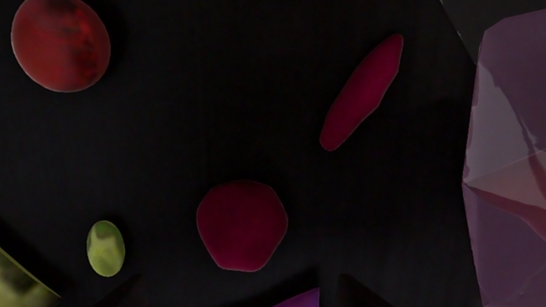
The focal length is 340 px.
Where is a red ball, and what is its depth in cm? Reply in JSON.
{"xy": [49, 35], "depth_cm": 11.2}
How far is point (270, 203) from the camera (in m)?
0.142
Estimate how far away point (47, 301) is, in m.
0.161
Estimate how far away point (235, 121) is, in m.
0.148
